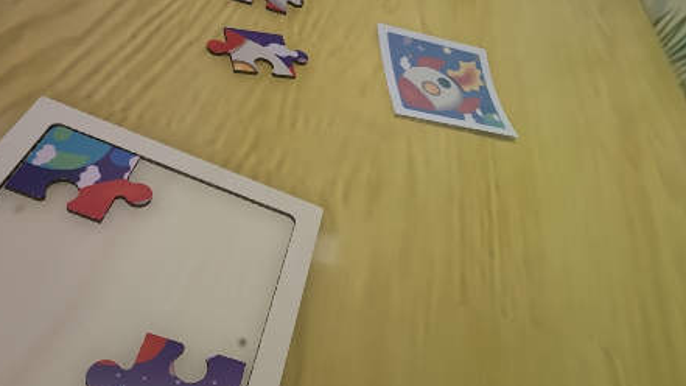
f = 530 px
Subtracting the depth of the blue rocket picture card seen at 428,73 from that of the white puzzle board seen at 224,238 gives -12.1 cm.
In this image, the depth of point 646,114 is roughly 38.4 cm.
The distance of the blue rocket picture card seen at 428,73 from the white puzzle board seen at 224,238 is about 17.2 cm.
